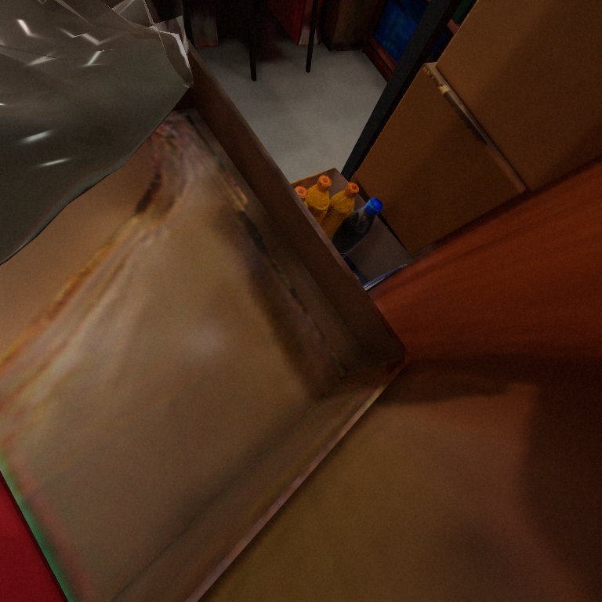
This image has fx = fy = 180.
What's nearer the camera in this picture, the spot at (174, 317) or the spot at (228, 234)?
The spot at (174, 317).
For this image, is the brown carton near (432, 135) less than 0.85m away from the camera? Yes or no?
yes
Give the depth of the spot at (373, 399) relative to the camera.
Around 0.093m.
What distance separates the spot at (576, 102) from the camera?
I'd say 0.251m.
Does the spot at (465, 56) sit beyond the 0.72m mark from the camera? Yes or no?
no
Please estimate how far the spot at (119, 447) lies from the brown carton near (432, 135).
Roughly 0.623m in a straight line.
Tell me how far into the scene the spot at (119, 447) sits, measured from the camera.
0.091m or so.
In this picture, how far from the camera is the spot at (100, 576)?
0.080m, roughly.
